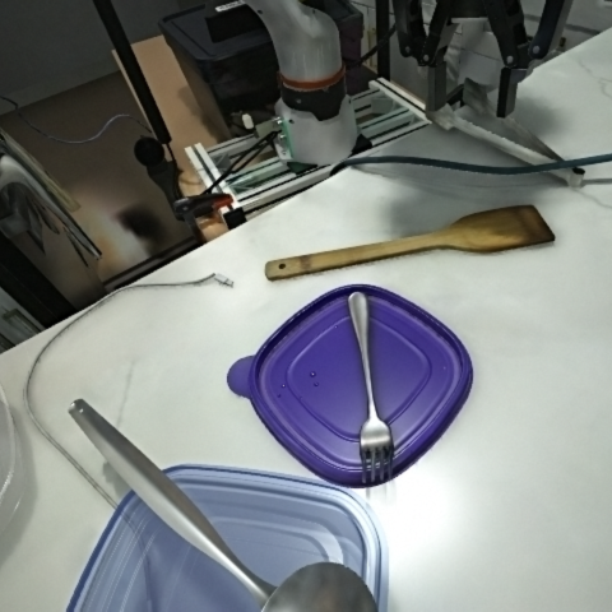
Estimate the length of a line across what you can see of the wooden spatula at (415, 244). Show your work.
True span ≈ 29.8 cm
Endpoints: (265, 272), (545, 221)
Span in the image = √((545 - 265)² + (272 - 221)²) = 285 px
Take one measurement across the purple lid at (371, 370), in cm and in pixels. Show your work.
True span ≈ 16.9 cm
Endpoints: (284, 448), (433, 316)
Span in the image = √((433 - 284)² + (448 - 316)²) = 199 px
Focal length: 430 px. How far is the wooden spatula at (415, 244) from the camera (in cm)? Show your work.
Distance = focal length × true span / span in the image = 430 × 29.8 / 285 = 45.0 cm
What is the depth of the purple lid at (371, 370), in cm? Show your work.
Distance = focal length × true span / span in the image = 430 × 16.9 / 199 = 36.5 cm
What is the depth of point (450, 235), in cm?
45.3
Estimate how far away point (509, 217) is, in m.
0.461
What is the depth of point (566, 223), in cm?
45.5
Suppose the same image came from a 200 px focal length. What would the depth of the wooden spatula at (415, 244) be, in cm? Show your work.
Distance = focal length × true span / span in the image = 200 × 29.8 / 285 = 20.9 cm
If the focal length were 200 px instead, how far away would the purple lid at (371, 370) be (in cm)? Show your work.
Distance = focal length × true span / span in the image = 200 × 16.9 / 199 = 17.0 cm
